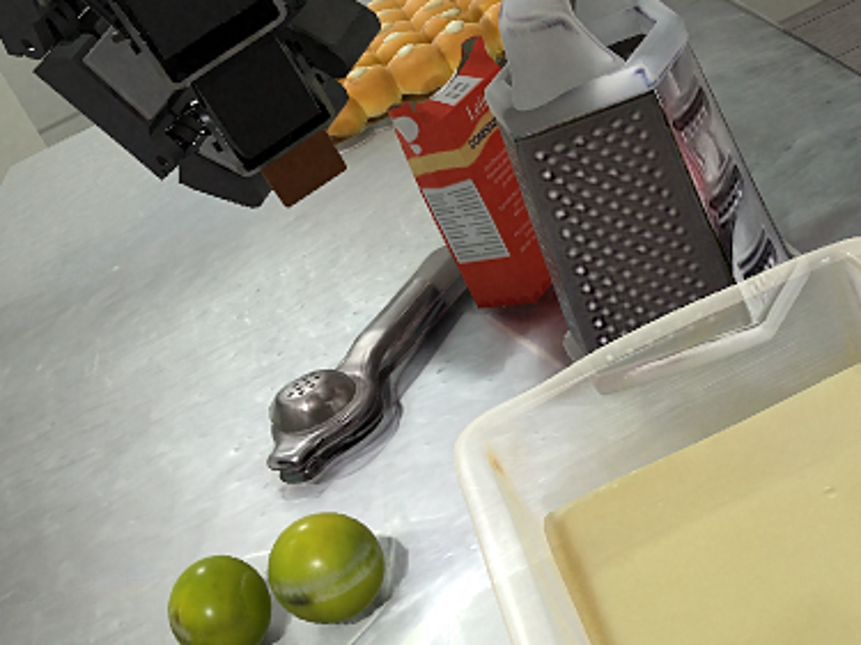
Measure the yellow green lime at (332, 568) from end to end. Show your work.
True span ≈ 5.1 cm
Endpoints: (268, 568), (385, 568)
Apparent span = 385 - 268 = 117 px
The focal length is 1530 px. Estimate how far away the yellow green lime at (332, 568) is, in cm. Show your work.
Depth = focal length × true span / apparent span = 1530 × 5.1 / 117 = 66.7 cm
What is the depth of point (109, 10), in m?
0.44
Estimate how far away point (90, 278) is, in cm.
131.0
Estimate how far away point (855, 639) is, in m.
0.48
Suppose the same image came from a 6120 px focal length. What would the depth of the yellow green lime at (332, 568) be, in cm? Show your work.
Depth = focal length × true span / apparent span = 6120 × 5.1 / 117 = 266.8 cm
